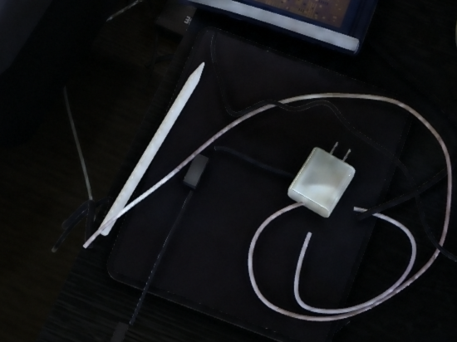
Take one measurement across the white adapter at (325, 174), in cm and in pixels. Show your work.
True size ≈ 5.0 cm
Endpoints: (306, 206), (336, 157)
Size in the image = √((336 − 306)² + (206 − 157)²) = 57 px
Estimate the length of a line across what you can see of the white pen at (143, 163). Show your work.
True size ≈ 16.4 cm
Endpoints: (111, 218), (204, 62)
Size in the image = √((204 − 111)² + (218 − 62)²) = 182 px
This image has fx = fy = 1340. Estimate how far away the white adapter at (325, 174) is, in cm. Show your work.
Distance from the camera = focal length × true size / size in the image = 1340 × 5.0 / 57 = 117.5 cm
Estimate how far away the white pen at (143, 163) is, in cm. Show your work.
Distance from the camera = focal length × true size / size in the image = 1340 × 16.4 / 182 = 120.7 cm
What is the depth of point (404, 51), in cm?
121.5
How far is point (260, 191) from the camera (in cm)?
116.0
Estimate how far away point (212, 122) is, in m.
1.175
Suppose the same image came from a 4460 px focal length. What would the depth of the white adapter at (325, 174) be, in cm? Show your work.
Distance from the camera = focal length × true size / size in the image = 4460 × 5.0 / 57 = 391.2 cm
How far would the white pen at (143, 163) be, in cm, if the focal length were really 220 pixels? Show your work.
Distance from the camera = focal length × true size / size in the image = 220 × 16.4 / 182 = 19.8 cm
